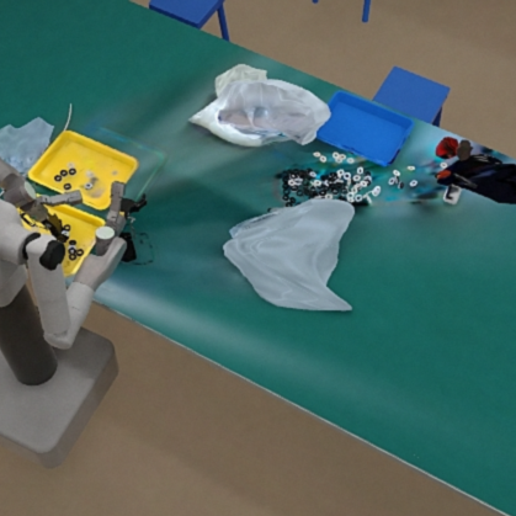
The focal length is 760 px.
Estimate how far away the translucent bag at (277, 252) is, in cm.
263.6
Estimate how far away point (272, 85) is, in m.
2.772
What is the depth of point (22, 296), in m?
2.391
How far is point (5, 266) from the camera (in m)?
2.122
